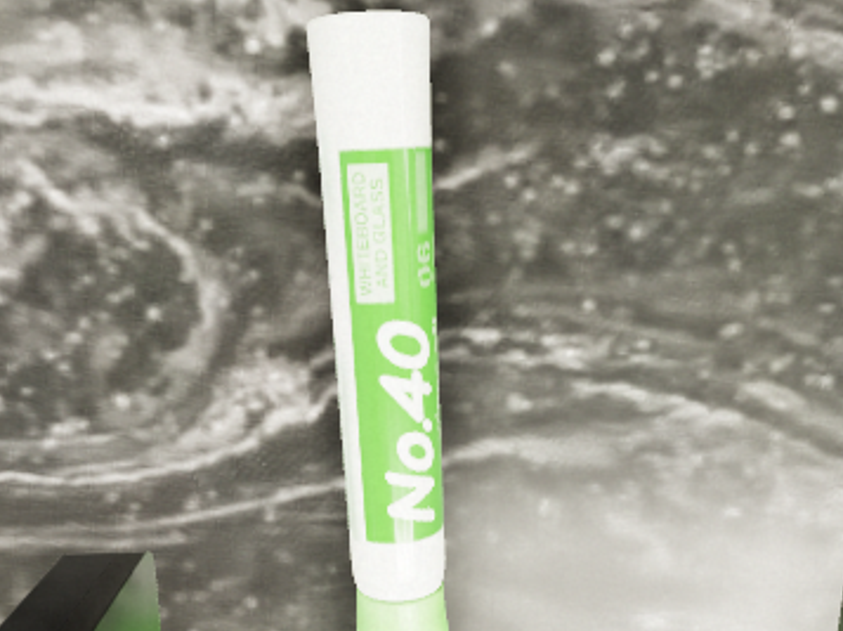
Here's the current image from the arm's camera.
Operator: Jaw opening for the green pen at (386, 450)?
Robot: 1.6 centimetres.
Operator: What's your best estimate of how long the green pen at (386, 450) is?
Robot: 9.1 centimetres.
